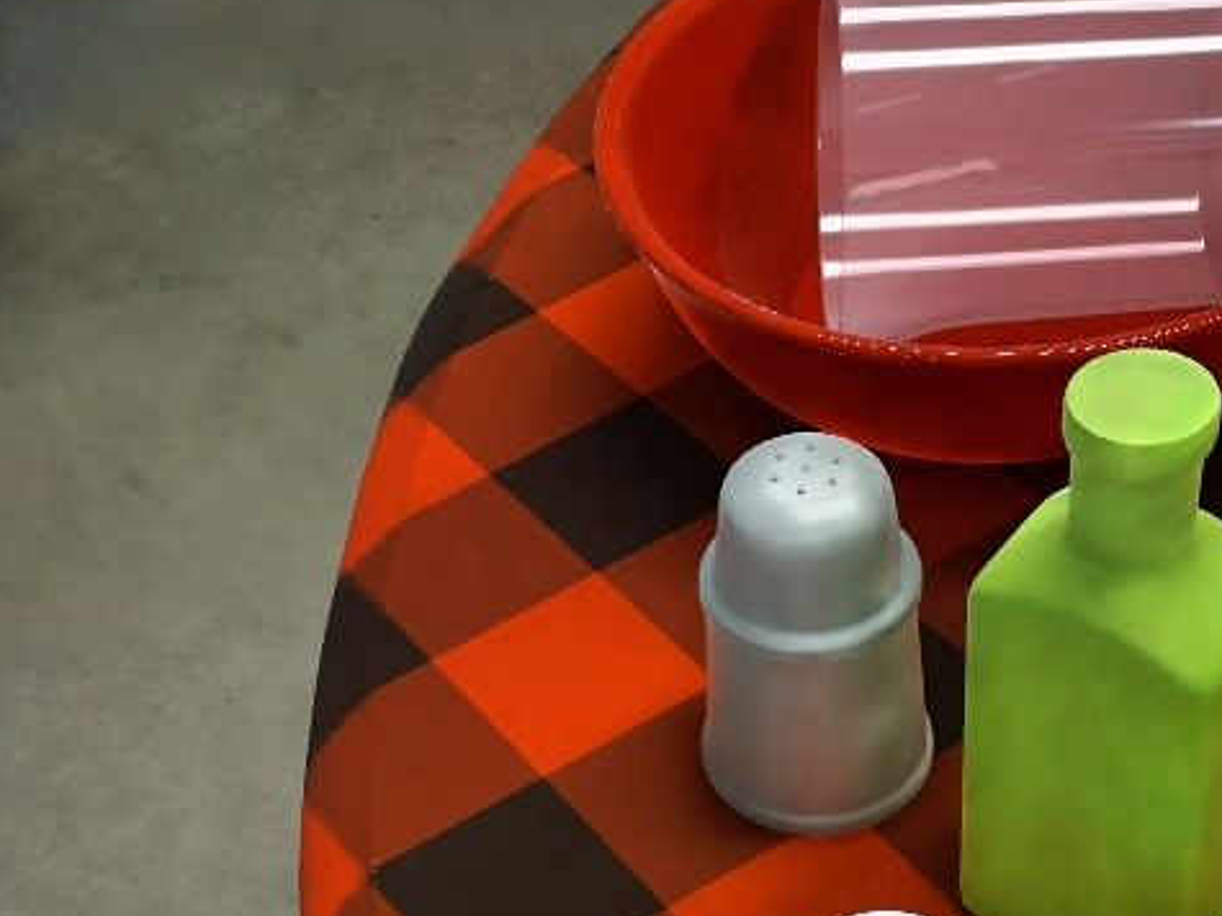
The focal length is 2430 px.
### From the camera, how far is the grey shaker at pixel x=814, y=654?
About 16.3 in.

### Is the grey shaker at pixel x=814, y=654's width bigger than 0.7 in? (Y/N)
Y.

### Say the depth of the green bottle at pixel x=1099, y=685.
About 14.4 in.

